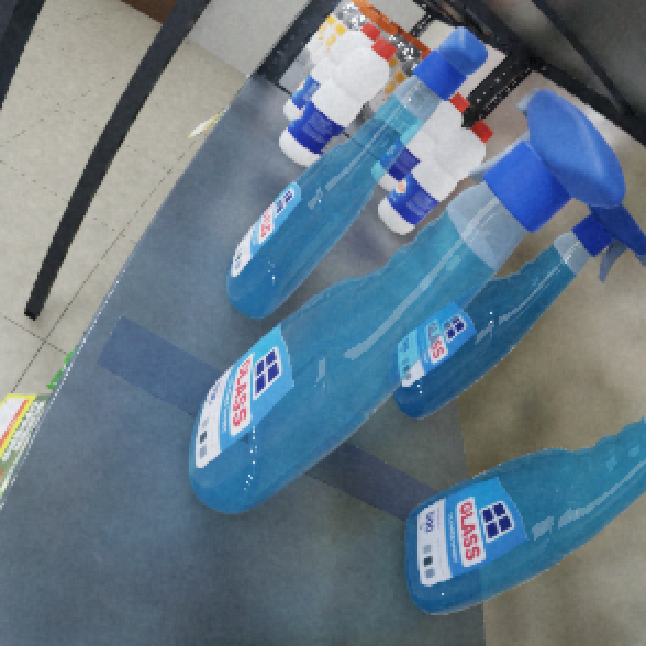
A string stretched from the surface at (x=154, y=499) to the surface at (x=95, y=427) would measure 5.3 cm.
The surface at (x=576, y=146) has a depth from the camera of 15.4 cm.
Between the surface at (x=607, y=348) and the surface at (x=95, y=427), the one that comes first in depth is the surface at (x=95, y=427).
